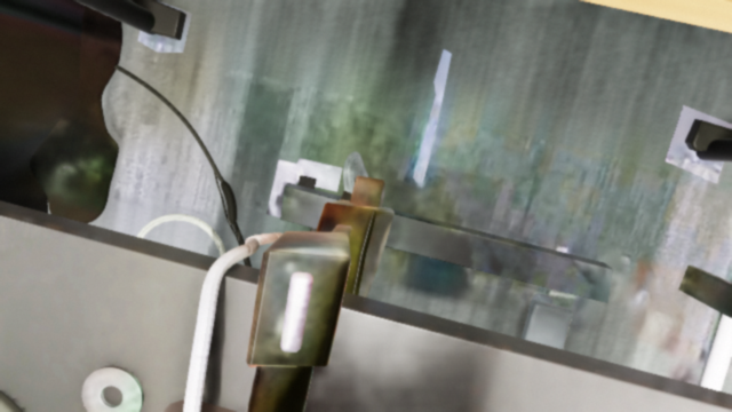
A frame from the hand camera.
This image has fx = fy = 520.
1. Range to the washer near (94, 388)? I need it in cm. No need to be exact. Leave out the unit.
17
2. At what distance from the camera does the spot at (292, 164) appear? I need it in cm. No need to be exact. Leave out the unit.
101
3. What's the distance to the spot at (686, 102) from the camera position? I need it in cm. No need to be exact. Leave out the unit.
95
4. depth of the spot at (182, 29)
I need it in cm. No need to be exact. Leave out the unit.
99
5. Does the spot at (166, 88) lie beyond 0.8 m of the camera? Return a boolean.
True
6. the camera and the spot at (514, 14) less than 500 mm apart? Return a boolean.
False
